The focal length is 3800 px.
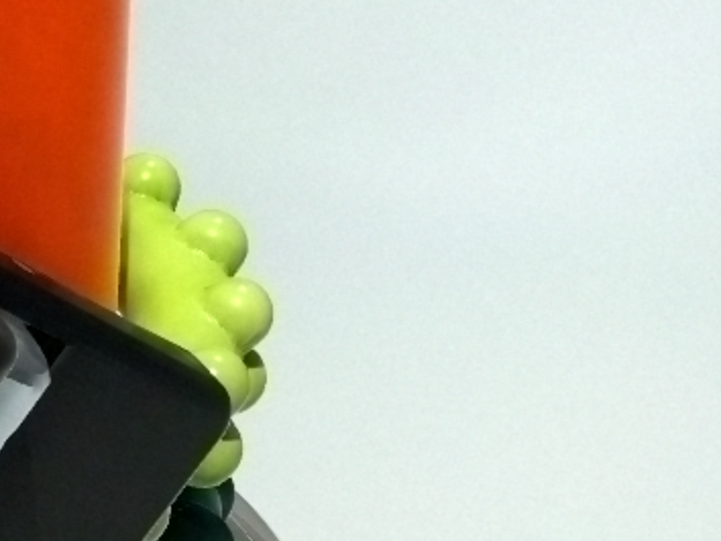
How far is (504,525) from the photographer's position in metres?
0.572

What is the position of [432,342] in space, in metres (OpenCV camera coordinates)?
(0.012, 0.012, 0.614)

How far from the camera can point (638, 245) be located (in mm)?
644

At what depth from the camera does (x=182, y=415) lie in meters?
0.326

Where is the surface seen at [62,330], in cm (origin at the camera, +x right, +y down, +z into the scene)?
(-2.5, 0.5, 31.4)

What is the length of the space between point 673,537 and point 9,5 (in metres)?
0.273

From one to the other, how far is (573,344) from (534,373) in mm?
11

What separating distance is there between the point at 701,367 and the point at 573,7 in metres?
0.124

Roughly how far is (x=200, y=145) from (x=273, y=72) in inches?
1.20

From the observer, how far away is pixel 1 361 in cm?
27.7

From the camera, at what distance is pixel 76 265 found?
1.106 ft

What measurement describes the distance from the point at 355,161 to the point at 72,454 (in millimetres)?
342

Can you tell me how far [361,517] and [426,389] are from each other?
0.123 feet

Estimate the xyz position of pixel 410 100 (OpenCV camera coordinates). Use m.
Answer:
(0.009, -0.031, 0.681)

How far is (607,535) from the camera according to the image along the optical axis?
0.571 meters

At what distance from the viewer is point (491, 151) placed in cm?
66.8

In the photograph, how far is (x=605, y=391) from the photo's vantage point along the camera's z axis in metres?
0.605

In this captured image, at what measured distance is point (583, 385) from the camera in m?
0.606
